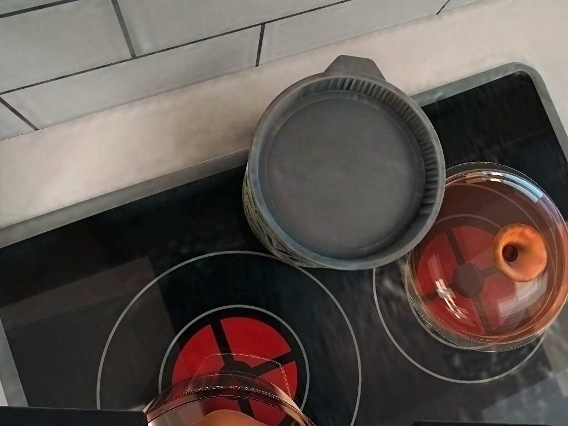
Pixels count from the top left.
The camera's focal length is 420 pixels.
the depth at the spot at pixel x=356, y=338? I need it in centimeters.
It's about 18.2 cm away.
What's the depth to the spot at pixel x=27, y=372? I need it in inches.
Approximately 6.4 in.
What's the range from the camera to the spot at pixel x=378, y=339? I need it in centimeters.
Its depth is about 18.3 cm.
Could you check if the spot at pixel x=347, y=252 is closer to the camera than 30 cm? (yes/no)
Yes.
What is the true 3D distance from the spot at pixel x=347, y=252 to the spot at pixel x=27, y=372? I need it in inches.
My estimate is 5.2 in.
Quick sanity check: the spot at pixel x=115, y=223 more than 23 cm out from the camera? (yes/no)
No.
